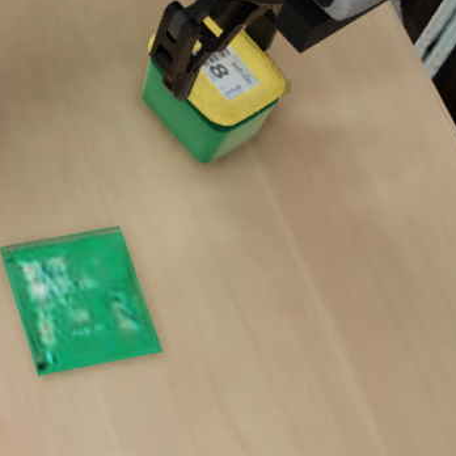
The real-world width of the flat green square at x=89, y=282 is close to 90mm.
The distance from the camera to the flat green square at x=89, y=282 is 910mm.
